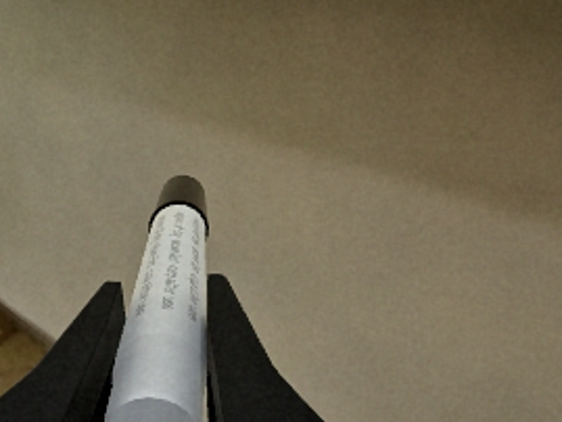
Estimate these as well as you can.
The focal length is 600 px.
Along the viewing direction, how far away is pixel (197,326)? 10.6 cm.
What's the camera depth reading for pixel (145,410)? 8.1 cm.
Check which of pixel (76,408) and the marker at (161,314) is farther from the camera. The marker at (161,314).
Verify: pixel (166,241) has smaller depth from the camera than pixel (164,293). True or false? False.
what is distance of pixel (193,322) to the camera 10.5 cm.
